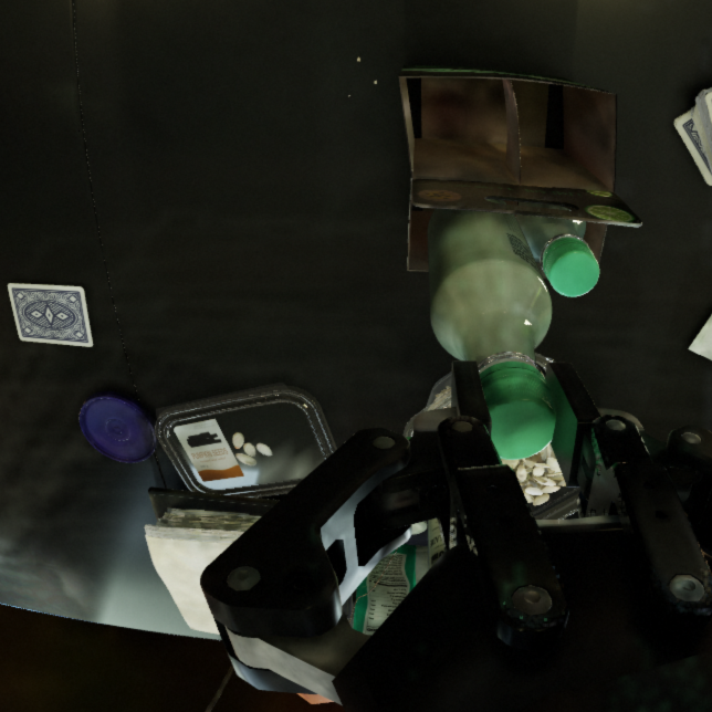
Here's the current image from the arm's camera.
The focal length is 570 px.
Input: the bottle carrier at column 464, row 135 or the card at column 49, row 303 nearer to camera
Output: the bottle carrier
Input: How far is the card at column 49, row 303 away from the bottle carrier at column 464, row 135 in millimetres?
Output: 388 millimetres
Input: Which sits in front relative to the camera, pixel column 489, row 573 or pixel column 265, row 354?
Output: pixel column 489, row 573
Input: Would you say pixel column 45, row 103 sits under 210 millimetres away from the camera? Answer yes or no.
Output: no
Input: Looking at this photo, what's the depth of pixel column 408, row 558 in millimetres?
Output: 598 millimetres
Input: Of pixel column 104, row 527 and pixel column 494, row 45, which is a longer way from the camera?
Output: pixel column 104, row 527
